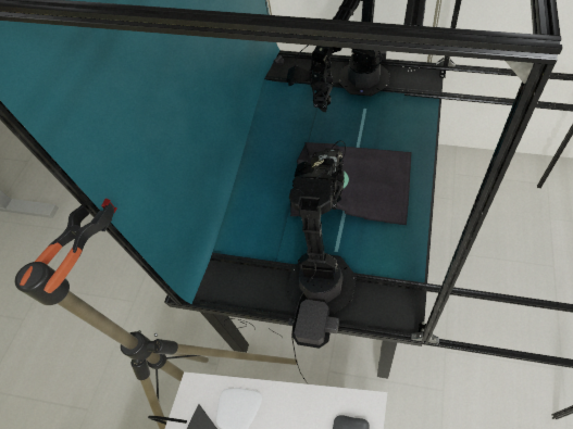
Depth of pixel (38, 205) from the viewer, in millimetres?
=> 2661
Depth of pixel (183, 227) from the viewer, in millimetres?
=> 1367
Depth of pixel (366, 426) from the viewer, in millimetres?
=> 1174
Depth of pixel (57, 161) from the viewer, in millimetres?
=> 850
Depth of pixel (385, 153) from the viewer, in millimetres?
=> 1650
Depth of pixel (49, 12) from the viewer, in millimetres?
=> 545
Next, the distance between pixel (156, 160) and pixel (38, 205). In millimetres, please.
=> 1803
